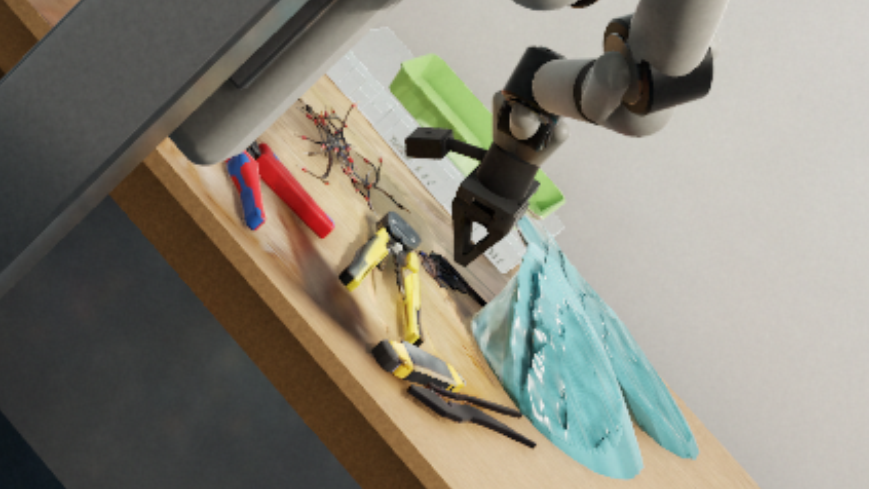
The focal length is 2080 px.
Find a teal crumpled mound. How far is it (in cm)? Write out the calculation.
Pixel: (543, 374)
Opposite edges: (507, 281), (605, 476)
Apparent size = √((605 − 507)² + (476 − 281)²) = 218 px
Physical size ≈ 22.3 cm
Depth = focal length × physical size / apparent size = 2080 × 22.3 / 218 = 212.8 cm
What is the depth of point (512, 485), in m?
1.95
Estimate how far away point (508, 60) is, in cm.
263.5
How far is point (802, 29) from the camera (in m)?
2.52
